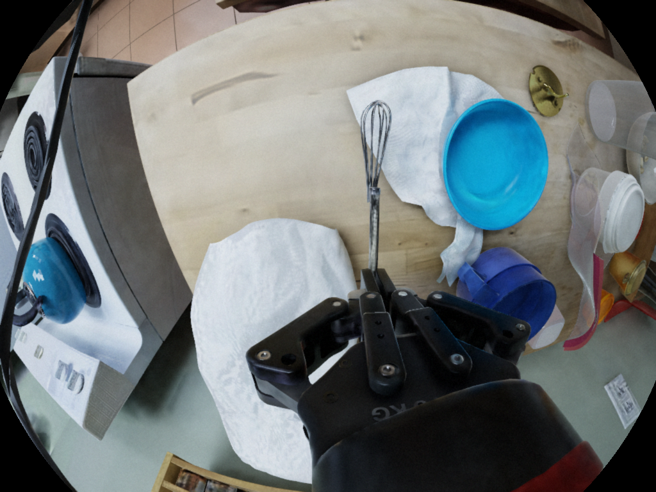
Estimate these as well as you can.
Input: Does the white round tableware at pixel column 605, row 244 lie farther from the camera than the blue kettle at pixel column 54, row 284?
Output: no
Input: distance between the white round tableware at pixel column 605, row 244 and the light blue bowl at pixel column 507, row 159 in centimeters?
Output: The light blue bowl at pixel column 507, row 159 lies at a distance from the white round tableware at pixel column 605, row 244 of about 16.1 centimetres.
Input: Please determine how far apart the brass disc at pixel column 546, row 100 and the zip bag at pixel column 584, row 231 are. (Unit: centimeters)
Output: Going straight from the brass disc at pixel column 546, row 100 to the zip bag at pixel column 584, row 231 covers 15.6 centimetres.
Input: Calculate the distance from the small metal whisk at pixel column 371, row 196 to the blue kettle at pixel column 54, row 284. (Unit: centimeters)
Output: The direct distance between the small metal whisk at pixel column 371, row 196 and the blue kettle at pixel column 54, row 284 works out to 56.0 centimetres.
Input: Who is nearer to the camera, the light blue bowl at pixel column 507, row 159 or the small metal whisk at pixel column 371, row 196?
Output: Comparing how far the light blue bowl at pixel column 507, row 159 and the small metal whisk at pixel column 371, row 196 are from the camera, the nearer is the small metal whisk.
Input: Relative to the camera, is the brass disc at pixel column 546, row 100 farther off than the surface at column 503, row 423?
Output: yes
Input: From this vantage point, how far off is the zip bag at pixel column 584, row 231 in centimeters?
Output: The scene depth at the zip bag at pixel column 584, row 231 is 17.2 centimetres.
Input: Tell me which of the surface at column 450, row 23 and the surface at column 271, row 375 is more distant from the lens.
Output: Between the surface at column 450, row 23 and the surface at column 271, row 375, the one lying at greater depth is the surface at column 450, row 23.
